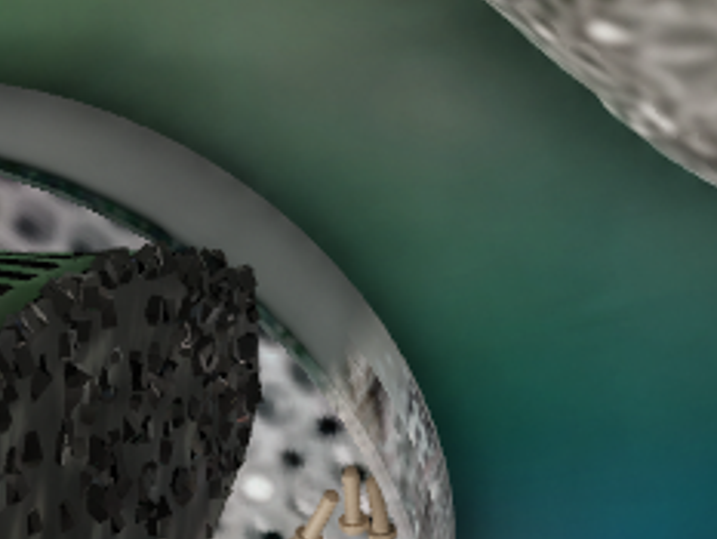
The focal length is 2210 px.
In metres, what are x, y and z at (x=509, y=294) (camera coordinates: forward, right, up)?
(0.246, 0.017, -0.003)

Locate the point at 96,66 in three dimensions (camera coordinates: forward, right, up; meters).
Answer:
(0.245, -0.029, 0.023)

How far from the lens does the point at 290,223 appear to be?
0.245 m

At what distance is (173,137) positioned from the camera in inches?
9.74

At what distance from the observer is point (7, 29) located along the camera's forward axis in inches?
9.68

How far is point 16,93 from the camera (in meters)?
0.244

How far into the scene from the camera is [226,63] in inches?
9.49

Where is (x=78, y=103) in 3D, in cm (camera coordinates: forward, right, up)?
(24.5, -3.1, 1.8)

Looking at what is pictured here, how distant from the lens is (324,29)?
0.774 feet

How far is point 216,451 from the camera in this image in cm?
11.9

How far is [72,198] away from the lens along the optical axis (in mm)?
229

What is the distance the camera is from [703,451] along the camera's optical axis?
0.821 feet
